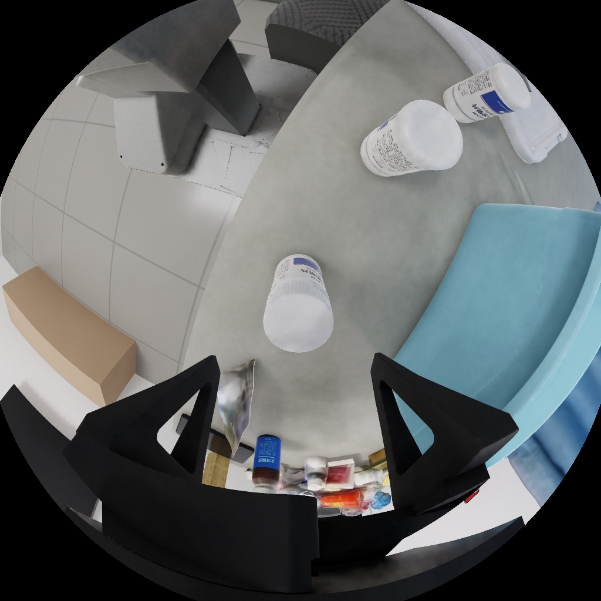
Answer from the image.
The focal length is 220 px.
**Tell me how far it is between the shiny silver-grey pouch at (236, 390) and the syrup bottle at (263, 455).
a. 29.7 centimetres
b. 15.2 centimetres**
b

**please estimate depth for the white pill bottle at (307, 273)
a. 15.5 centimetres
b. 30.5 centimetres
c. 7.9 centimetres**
a

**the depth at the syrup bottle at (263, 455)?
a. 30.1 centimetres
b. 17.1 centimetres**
a

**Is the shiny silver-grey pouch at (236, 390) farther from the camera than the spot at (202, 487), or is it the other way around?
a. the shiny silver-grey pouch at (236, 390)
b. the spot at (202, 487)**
a

